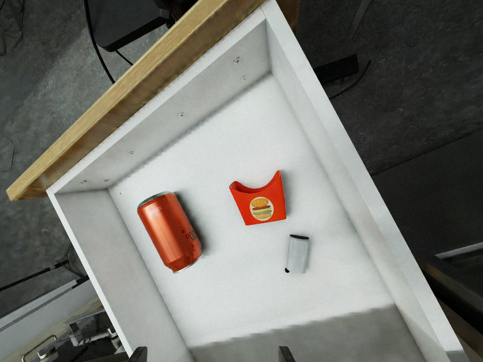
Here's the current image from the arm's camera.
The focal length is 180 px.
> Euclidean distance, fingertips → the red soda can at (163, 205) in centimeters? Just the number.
19.0
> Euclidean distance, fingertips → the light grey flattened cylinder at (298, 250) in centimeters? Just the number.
17.7
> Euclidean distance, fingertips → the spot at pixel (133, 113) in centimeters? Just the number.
25.0
